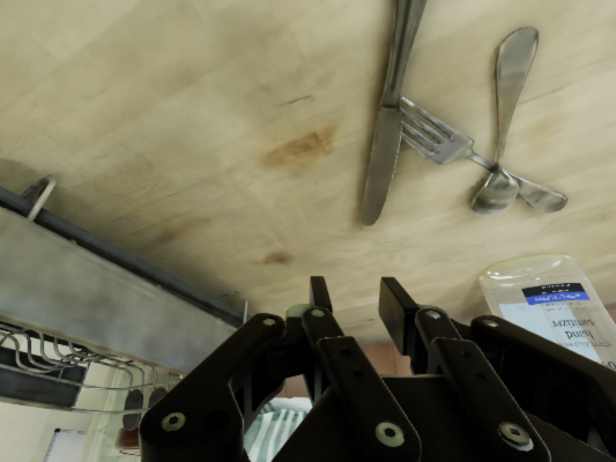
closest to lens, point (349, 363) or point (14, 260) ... Point (349, 363).
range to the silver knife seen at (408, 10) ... 169 millimetres.
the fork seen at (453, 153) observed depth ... 237 millimetres.
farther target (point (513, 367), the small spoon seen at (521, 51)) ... The small spoon seen at (521, 51).
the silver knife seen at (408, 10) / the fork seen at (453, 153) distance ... 103 millimetres.
